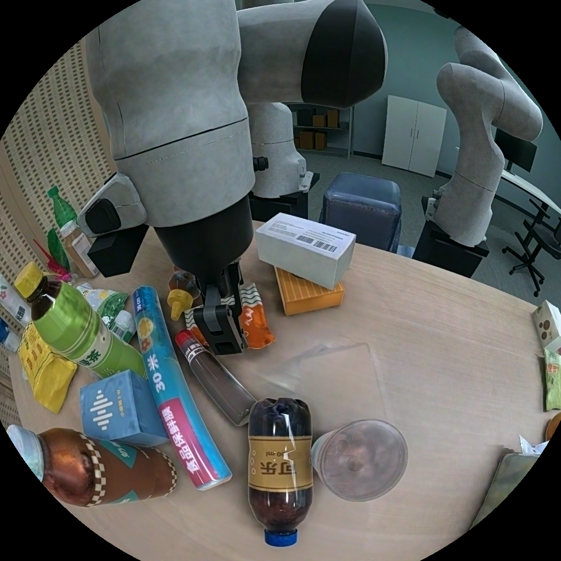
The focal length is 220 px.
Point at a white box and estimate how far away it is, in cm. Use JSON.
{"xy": [331, 257], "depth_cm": 24.2}
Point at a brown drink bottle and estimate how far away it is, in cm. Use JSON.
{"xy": [120, 461], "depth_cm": 9.1}
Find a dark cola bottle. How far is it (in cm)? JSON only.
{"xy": [276, 456], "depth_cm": 13.2}
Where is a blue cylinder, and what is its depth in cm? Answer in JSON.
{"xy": [178, 429], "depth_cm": 15.8}
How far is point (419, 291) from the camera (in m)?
0.30
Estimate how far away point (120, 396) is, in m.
0.15
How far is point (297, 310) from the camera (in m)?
0.29
